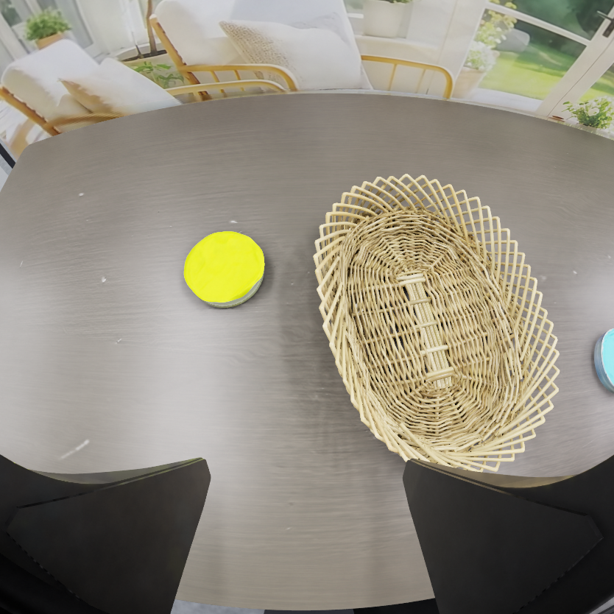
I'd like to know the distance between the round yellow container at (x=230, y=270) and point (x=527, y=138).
My estimate is 57.7 centimetres.
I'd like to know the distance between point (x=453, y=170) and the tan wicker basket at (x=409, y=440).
My estimate is 38.8 centimetres.
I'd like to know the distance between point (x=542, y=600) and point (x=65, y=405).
My estimate is 44.8 centimetres.
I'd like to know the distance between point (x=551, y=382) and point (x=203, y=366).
My estimate is 35.0 centimetres.
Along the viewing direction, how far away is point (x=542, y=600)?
That's 3.5 centimetres.
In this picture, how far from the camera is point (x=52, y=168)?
About 49.6 centimetres from the camera.
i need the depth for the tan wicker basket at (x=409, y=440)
Maybe 29.3 centimetres.
